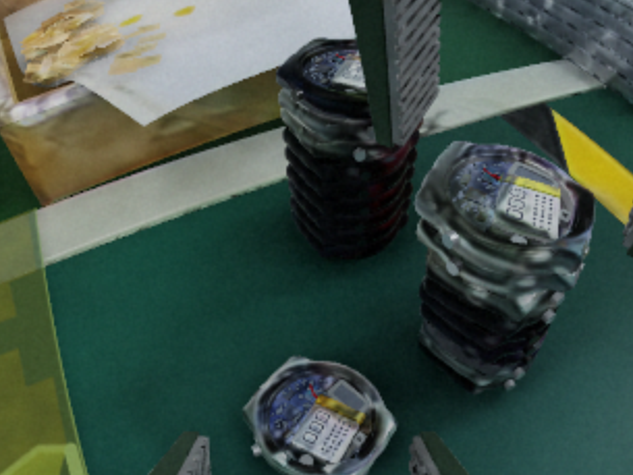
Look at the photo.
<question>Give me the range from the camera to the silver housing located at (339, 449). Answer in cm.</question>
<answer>approximately 17.1 cm</answer>
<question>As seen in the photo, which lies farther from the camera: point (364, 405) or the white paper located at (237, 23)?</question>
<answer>the white paper located at (237, 23)</answer>
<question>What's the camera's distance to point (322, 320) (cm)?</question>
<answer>approximately 21.9 cm</answer>
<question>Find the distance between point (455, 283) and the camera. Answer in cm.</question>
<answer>approximately 14.8 cm</answer>
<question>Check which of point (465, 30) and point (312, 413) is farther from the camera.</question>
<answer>point (465, 30)</answer>
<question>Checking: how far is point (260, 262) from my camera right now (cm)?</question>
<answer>approximately 24.0 cm</answer>
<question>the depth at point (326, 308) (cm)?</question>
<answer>approximately 22.3 cm</answer>
